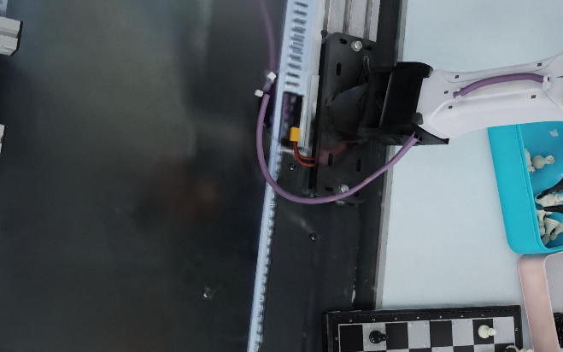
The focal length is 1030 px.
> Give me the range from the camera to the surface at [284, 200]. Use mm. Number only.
1207
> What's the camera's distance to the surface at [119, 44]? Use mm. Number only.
1139
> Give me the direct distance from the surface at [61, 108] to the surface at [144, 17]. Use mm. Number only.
146
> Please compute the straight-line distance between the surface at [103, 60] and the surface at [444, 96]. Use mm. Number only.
373
